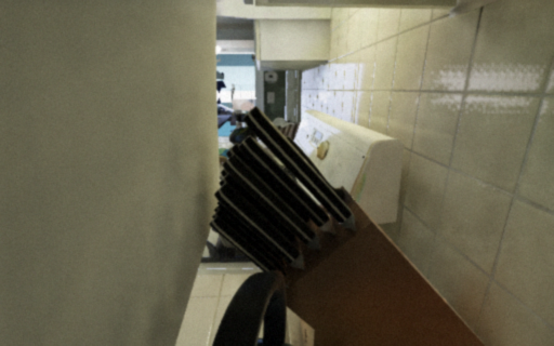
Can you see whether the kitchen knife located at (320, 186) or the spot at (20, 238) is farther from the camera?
kitchen knife located at (320, 186)

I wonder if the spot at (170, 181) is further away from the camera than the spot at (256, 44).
No.

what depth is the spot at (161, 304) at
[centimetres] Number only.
15.6

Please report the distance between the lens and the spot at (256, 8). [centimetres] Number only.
105.4

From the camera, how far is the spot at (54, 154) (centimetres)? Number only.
7.5

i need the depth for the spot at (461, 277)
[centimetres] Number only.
39.1

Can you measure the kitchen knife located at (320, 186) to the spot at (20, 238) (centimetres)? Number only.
21.1

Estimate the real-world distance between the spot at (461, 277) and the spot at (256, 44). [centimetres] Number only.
104.2

